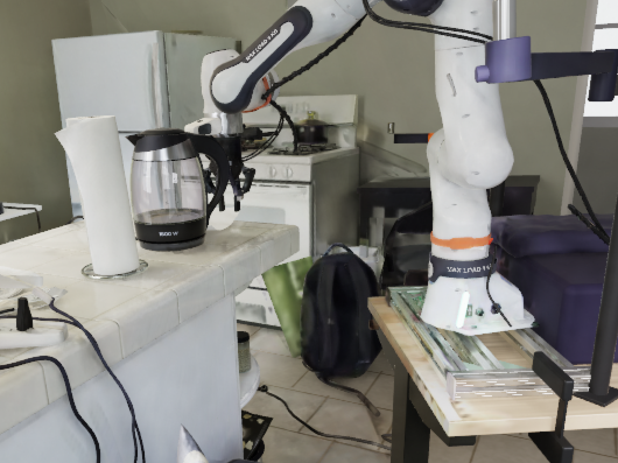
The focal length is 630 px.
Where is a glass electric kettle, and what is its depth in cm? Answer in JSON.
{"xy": [167, 166], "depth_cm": 125.9}
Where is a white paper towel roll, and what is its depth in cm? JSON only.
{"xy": [107, 191], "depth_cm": 112.1}
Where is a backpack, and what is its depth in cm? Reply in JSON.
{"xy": [325, 304], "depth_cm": 258.4}
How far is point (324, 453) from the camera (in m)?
2.230
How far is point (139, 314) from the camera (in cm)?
98.1
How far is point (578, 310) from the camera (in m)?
1.150
